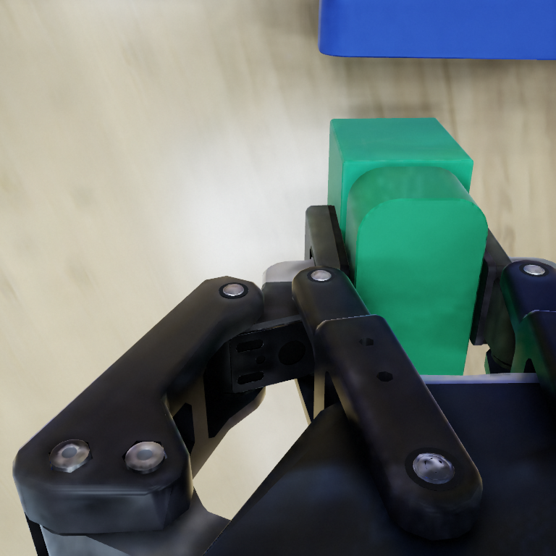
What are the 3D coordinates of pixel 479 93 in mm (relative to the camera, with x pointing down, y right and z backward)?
(-62, 68, -206)

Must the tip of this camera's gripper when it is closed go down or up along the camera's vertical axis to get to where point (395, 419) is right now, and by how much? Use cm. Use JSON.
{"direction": "down", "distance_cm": 3.0}

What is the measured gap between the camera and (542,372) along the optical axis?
95mm

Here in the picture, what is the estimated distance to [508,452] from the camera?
0.09 metres

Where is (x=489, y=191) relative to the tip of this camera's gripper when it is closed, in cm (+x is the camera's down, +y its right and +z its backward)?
(-2.1, 4.6, -5.2)

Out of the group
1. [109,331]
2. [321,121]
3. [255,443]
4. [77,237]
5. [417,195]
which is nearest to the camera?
[417,195]

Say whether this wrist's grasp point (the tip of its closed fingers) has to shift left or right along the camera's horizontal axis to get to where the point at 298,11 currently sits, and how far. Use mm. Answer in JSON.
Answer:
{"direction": "left", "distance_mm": 24}

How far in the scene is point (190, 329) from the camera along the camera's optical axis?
10.8cm

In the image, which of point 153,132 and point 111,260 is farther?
point 111,260

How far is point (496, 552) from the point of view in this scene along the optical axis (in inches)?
2.82

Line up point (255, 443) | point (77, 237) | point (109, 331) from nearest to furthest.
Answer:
point (77, 237)
point (109, 331)
point (255, 443)

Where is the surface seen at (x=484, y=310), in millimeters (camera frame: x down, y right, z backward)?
(7, 47, -139)

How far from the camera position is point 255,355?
0.12m

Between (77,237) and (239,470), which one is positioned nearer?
(77,237)

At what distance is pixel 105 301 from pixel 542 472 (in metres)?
0.20

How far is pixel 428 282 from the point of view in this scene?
0.14 m

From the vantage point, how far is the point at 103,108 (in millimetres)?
211

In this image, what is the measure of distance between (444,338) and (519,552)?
0.07 m

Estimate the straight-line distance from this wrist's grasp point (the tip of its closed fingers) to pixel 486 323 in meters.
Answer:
0.04

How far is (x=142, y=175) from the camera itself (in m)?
0.22

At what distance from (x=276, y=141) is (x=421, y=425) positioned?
152 millimetres

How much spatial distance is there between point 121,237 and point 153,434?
0.16 m

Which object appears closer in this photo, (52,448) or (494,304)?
(52,448)

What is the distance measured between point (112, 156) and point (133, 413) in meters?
0.15

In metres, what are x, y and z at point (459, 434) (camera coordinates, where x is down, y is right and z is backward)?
(0.023, 0.026, -0.088)

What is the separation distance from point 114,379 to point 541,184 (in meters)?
0.18

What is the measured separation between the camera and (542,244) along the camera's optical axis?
233 mm
